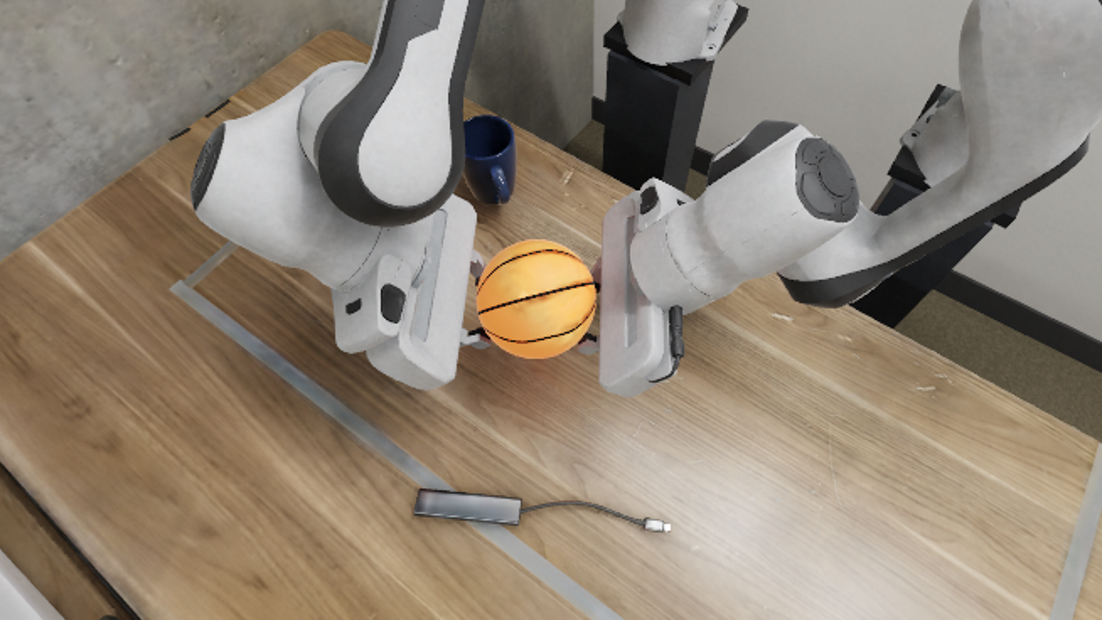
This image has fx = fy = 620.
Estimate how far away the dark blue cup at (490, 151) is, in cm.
85.0
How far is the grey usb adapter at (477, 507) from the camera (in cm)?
65.5
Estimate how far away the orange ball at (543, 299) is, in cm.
59.9
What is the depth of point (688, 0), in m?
0.93
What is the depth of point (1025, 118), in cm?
38.7
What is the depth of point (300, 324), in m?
0.78
